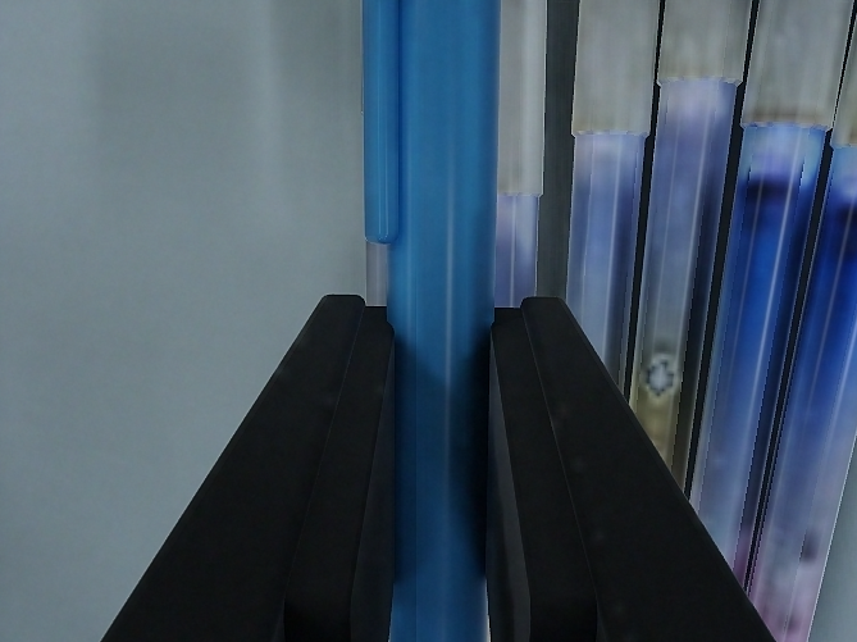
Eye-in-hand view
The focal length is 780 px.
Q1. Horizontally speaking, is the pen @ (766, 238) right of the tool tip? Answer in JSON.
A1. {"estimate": true}

